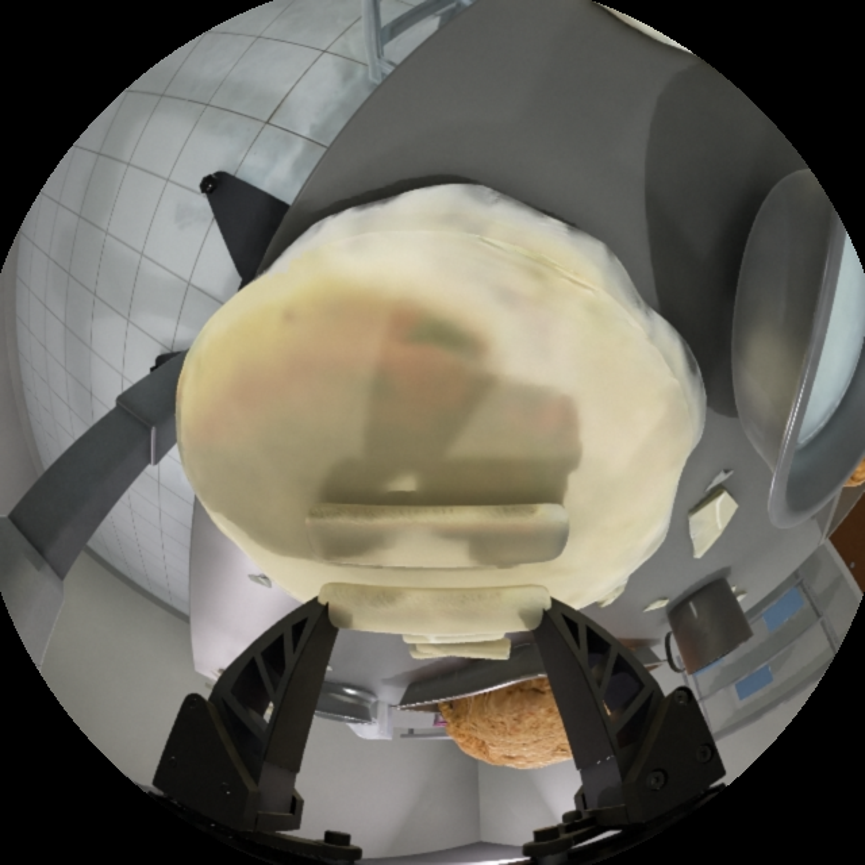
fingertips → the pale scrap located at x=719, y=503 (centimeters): 19.9
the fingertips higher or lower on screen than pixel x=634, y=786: higher
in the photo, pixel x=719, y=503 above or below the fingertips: above
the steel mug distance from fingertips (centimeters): 34.9
